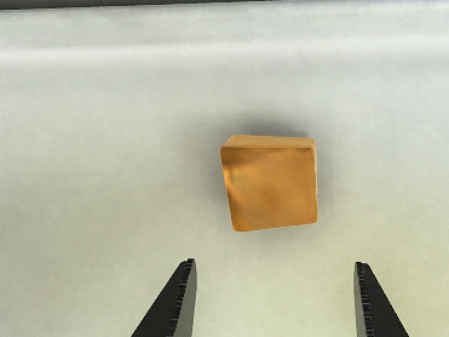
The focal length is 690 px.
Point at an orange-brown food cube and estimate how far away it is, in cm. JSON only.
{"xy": [285, 183], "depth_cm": 14.1}
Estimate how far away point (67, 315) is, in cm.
16.5
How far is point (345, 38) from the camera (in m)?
0.15
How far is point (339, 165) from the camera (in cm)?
15.7
